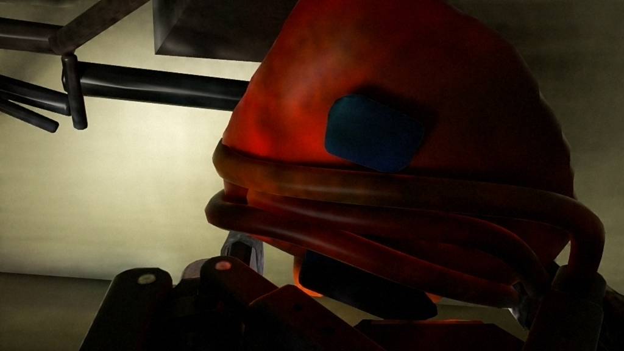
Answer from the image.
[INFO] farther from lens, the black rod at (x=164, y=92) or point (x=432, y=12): The black rod at (x=164, y=92)
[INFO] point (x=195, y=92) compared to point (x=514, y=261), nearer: Point (x=514, y=261)
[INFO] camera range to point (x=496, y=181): 9 cm
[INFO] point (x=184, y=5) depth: 11 cm
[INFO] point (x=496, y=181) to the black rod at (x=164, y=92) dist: 9 cm
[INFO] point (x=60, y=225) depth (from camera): 25 cm
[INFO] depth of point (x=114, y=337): 8 cm
